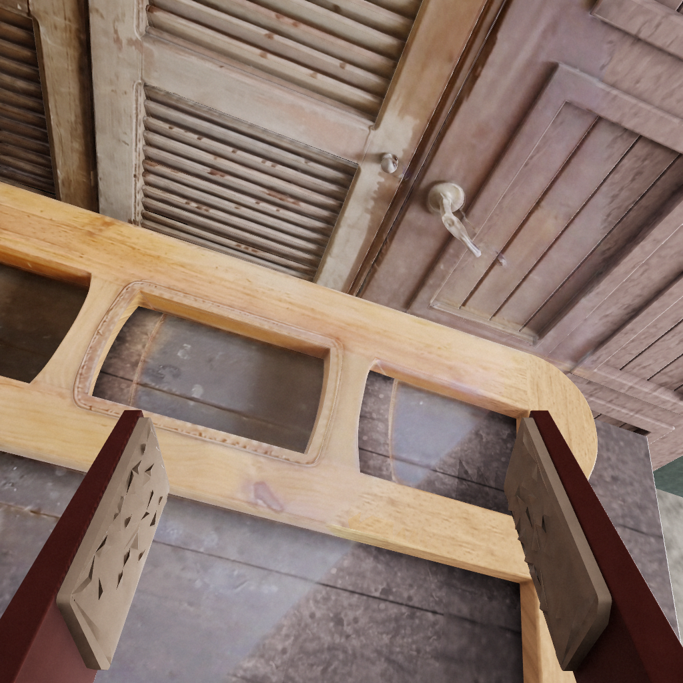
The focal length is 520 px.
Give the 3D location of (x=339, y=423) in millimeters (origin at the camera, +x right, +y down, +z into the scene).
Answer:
(-2, 107, 685)

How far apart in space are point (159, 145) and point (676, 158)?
0.83 m

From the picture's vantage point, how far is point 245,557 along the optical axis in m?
0.62

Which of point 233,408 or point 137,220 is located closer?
point 233,408

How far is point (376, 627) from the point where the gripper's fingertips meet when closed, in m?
0.60

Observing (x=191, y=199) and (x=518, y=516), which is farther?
(x=191, y=199)

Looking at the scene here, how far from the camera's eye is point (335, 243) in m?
0.98

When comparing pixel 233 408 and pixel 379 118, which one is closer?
pixel 233 408

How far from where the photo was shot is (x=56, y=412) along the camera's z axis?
1.940 feet

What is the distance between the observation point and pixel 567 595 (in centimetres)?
8.5

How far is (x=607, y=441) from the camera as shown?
0.88 metres

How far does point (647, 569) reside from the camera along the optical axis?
776 millimetres

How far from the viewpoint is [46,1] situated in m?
0.74

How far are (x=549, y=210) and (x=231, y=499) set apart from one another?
2.274ft

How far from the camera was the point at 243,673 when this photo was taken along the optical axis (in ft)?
1.84

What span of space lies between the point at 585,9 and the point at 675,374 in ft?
2.62

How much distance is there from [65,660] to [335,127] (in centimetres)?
82.3

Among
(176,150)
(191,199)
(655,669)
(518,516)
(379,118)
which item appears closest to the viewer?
(655,669)

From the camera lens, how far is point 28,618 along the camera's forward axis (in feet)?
0.24

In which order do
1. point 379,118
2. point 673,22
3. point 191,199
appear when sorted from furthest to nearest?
point 191,199 → point 379,118 → point 673,22

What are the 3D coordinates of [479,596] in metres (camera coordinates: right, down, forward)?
(0.180, 0.333, 0.680)

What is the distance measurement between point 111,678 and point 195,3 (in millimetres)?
831

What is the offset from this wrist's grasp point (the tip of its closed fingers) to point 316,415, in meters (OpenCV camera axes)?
(-0.033, 0.078, 0.602)

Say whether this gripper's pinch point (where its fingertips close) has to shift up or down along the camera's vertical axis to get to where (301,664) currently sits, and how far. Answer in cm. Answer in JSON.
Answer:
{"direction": "down", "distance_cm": 33.6}

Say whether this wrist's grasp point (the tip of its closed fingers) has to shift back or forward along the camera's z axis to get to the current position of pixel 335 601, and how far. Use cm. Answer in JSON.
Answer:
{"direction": "forward", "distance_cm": 51.3}

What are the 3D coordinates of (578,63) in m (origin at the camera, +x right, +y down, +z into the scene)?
(0.318, -0.373, 0.701)

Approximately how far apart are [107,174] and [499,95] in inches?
26.65
